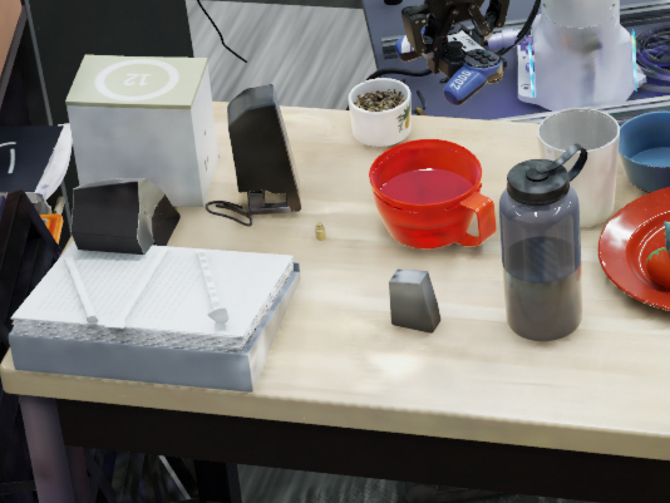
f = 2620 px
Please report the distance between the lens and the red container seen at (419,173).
10.7 feet
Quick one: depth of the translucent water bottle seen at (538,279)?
9.7 feet
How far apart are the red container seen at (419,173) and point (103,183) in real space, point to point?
1.3 feet
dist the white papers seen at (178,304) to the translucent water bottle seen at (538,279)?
1.4 feet
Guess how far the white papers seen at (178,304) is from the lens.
10.0 feet
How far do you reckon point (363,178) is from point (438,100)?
1.7 feet
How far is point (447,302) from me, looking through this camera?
10.2 feet
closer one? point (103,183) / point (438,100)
point (103,183)
